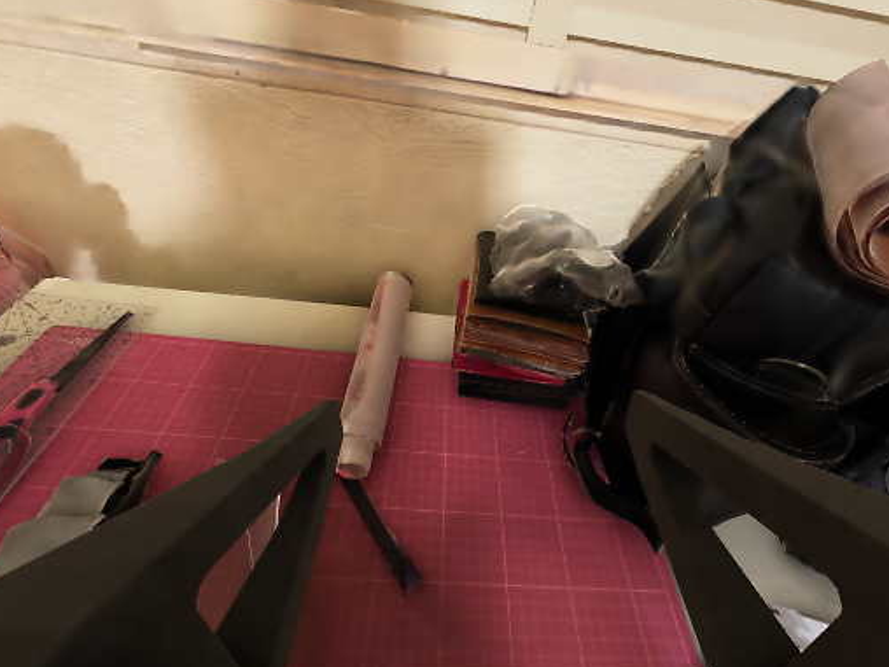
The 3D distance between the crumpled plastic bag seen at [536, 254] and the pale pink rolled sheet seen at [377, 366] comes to 182 millimeters.
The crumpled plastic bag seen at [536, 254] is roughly 86 millimeters across.
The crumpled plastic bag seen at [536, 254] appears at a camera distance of 323 millimeters.
